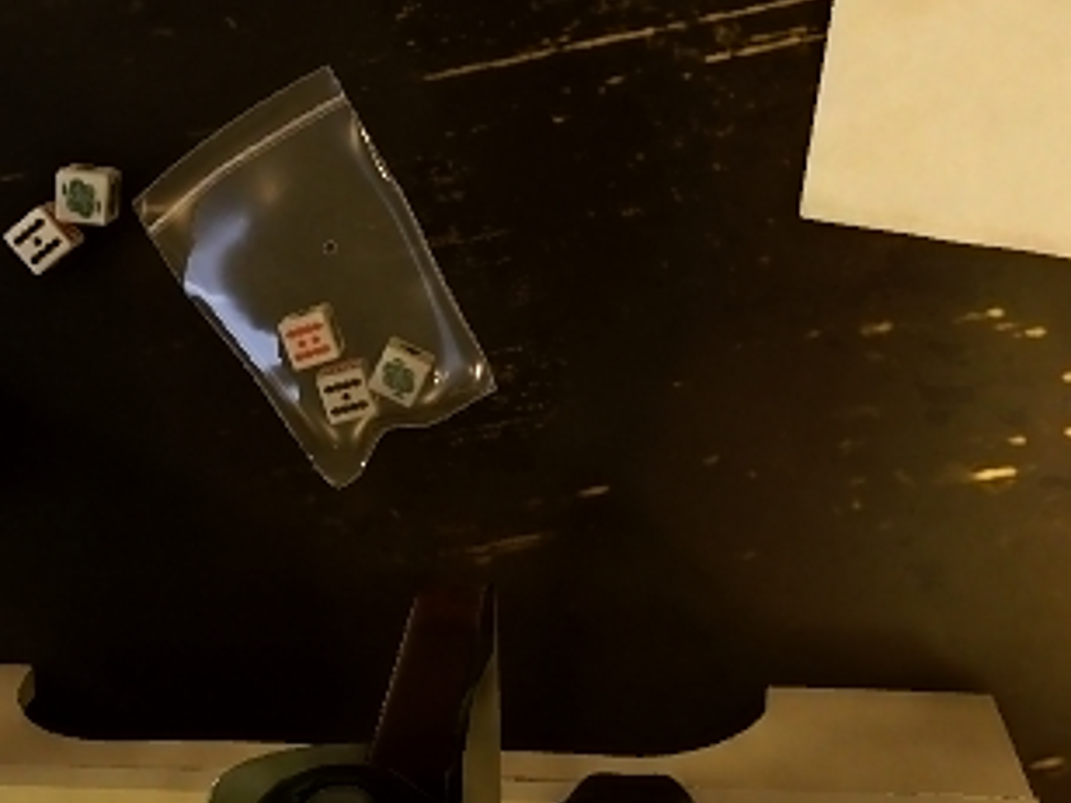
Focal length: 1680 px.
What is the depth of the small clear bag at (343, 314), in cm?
52.4
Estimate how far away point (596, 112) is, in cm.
53.3
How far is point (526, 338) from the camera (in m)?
0.555
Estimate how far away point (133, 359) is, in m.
0.555
